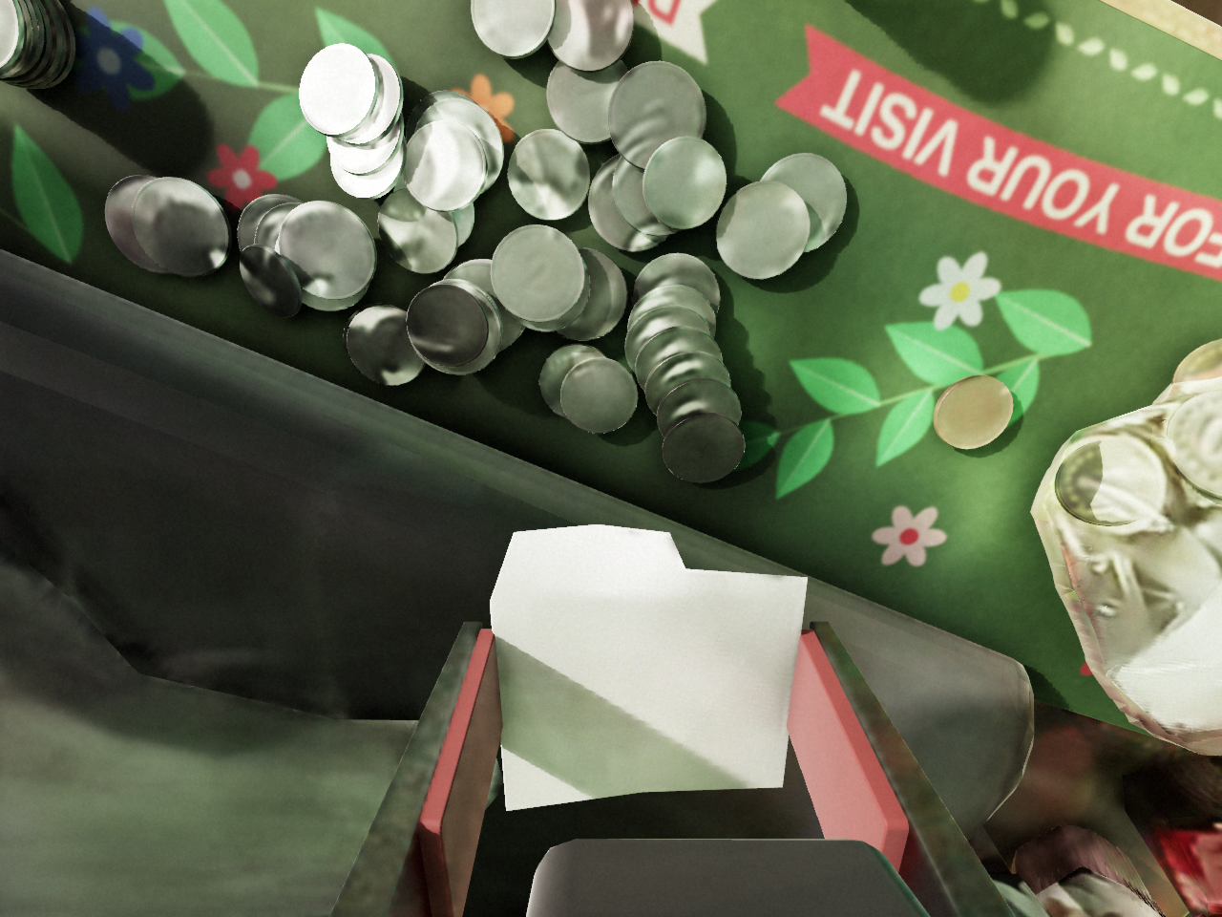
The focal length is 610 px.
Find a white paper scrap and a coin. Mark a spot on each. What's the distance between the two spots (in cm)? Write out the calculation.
White paper scrap: pixel (594, 696), depth ≈ 12.1 cm
Coin: pixel (702, 449), depth ≈ 18.4 cm
Gap in the image plane ≈ 5.9 cm
Depth gap = 18.4 − 12.1 = 6.3 cm
Total distance = √(gap in the image plane² + depth gap²) = √(5.9² + 6.3²) = 8.6 cm
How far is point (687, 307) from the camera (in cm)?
16.8
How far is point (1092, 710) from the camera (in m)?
0.228
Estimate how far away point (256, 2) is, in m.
0.148
